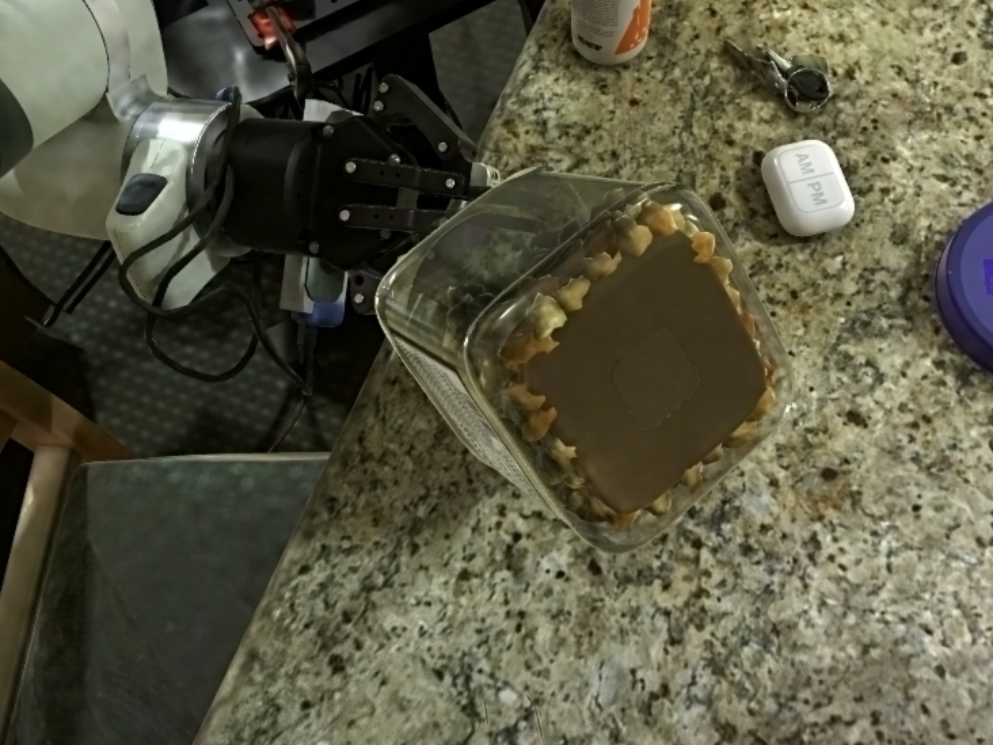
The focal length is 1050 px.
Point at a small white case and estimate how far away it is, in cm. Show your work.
Position in the image: (813, 206)
Edge pixels: (790, 144), (824, 231)
Size in pixels = √((824 - 790)² + (231 - 144)²) = 93 px
True size ≈ 5.8 cm
Distance from the camera = focal length × true size / size in pixels = 1050 × 5.8 / 93 = 65.5 cm
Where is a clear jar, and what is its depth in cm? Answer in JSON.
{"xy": [615, 428], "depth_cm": 40.2}
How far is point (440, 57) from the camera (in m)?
1.884
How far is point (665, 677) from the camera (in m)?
0.538
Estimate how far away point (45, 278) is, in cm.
176.6
